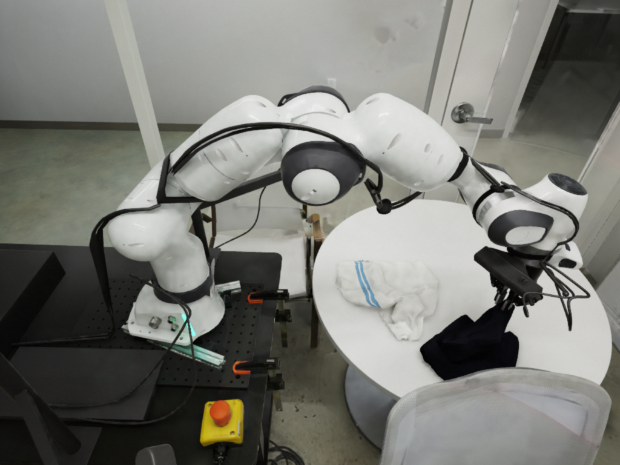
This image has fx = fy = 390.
- farther target (the white towel at 405,291, the emergency stop box at 214,432): white towel
- farther target (the point at 421,164, the emergency stop button at 220,409): emergency stop button at 220,409
- farther target (the point at 227,239, the point at 207,447): point at 227,239
- farther target (the point at 573,211, the point at 257,272): point at 257,272
- farther target (the point at 284,431, the point at 246,312): point at 284,431
- estimated 3D distance, the white towel at 405,291 to the point at 421,164 (cm): 71.6
- the emergency stop box at 214,432 ↔ the emergency stop button at 220,409 distance (cm): 5.2
